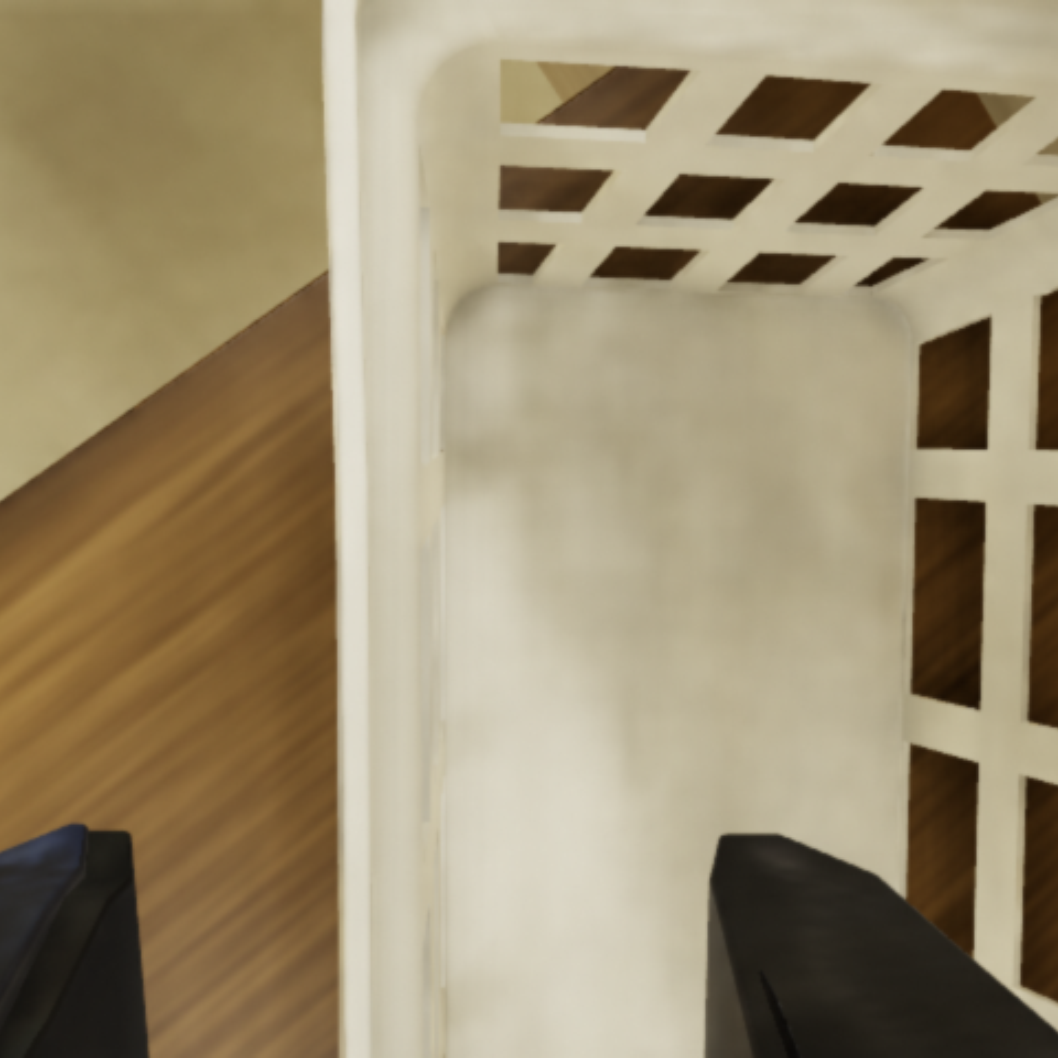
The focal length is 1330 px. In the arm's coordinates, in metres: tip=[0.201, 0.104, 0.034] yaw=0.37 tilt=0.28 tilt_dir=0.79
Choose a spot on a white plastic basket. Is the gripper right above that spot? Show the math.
White plastic basket: at (695, 629)
Where the gripper would land: (342, 790)
Gap right in the picture ~ 0.042 m
Gap up in the picture ~ 0.018 m
Picture right, in the arm's axes = (cos(yaw), sin(yaw)) = (cos(0.37), sin(0.37)) = (0.932, 0.362)
Picture up, in the arm's axes = (-sin(yaw), cos(yaw)) = (-0.362, 0.932)
Move = gap right * picture right + gap up * picture up = 0.042 * (0.932, 0.362) + 0.018 * (-0.362, 0.932) = (0.033, 0.032) m
Target = tip + move = (0.201, 0.104) + (0.033, 0.032) = (0.234, 0.136) m
Length of the move = sqrt(0.033**2 + 0.032**2) = 0.046 m
Lined up (within 0.02 m)? 0.046 >= 0.02, so no
